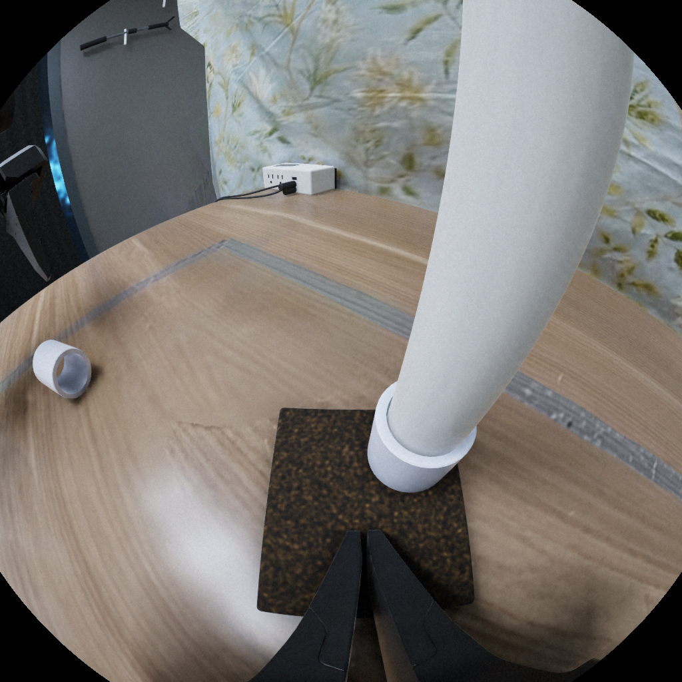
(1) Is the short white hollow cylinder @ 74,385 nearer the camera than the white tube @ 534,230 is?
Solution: no
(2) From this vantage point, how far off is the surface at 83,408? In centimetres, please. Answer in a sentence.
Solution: From the lens, the surface at 83,408 is about 12.5 centimetres away.
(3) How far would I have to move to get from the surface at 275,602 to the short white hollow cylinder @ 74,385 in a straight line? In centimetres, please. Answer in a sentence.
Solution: The short white hollow cylinder @ 74,385 lies at a distance from the surface at 275,602 of about 18.4 centimetres.
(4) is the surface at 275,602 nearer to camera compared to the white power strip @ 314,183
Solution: yes
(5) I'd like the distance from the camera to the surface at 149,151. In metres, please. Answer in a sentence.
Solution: The surface at 149,151 lies at roughly 1.038 metres from the camera.
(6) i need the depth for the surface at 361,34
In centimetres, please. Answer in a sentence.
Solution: Measured from the camera, the surface at 361,34 is 20.5 centimetres away.
